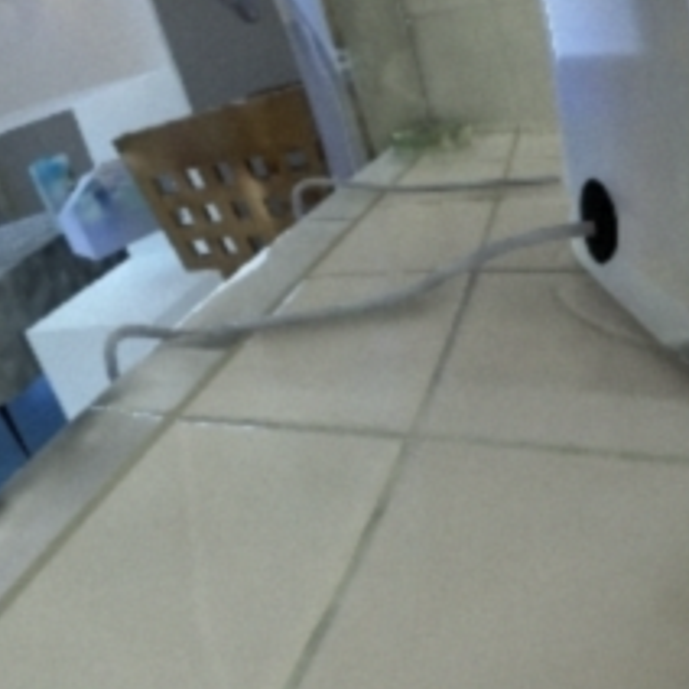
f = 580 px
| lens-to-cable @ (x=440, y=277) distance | 21 centimeters |
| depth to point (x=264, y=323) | 22 centimeters |
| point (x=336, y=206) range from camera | 37 centimeters |
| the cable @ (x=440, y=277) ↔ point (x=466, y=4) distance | 41 centimeters |
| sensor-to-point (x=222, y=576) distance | 12 centimeters |
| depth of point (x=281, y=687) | 9 centimeters |
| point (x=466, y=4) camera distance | 48 centimeters |
